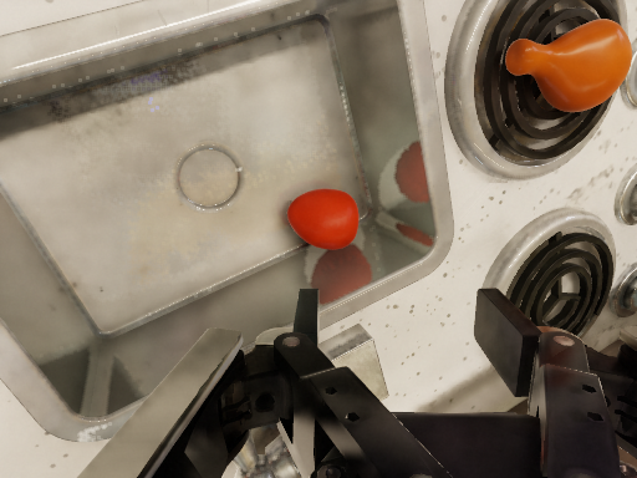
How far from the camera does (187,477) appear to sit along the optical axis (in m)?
0.077

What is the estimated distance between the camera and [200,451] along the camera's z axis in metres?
0.091

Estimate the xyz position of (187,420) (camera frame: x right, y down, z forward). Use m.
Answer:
(-0.026, 0.036, 0.084)

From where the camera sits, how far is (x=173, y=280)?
281 millimetres

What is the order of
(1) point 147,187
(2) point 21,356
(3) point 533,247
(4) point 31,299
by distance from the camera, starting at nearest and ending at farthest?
(2) point 21,356 → (4) point 31,299 → (1) point 147,187 → (3) point 533,247

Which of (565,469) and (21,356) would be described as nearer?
(565,469)

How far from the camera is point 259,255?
11.78 inches

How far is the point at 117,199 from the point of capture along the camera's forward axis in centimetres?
25.1

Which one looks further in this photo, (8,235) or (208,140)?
(208,140)

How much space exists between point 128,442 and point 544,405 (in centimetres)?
7.9

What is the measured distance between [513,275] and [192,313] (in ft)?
0.717

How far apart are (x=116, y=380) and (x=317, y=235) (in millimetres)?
146

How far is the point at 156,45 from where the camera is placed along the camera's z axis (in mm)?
181

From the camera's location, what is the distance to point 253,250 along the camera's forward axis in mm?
296

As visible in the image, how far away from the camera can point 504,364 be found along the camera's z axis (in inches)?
5.34

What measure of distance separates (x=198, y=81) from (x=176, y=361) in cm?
16.3

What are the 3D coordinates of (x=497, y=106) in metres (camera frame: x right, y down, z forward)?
(0.098, -0.073, 0.231)
